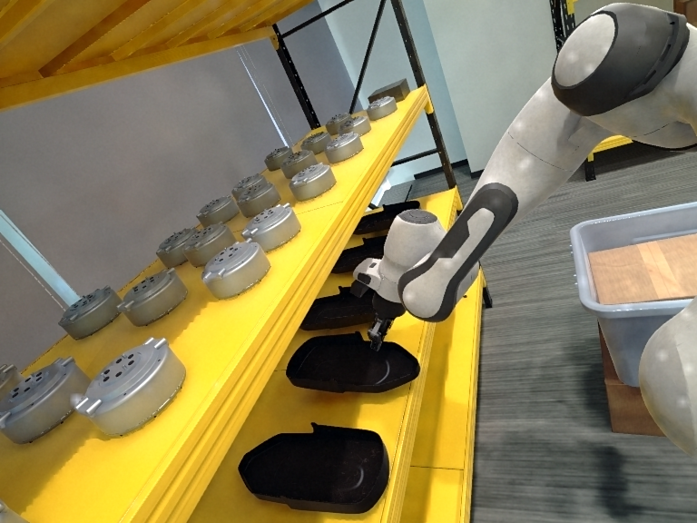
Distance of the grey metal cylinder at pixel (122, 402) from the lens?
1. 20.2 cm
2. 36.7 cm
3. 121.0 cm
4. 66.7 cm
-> 2
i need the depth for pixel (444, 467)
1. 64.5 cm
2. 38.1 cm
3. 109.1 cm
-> 3
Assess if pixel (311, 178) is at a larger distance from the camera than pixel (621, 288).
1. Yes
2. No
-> 2
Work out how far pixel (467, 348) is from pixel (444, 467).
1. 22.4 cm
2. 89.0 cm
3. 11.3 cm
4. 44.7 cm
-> 4
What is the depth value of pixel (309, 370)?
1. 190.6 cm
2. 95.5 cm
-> 2
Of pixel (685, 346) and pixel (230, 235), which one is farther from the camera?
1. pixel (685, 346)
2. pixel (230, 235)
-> 2
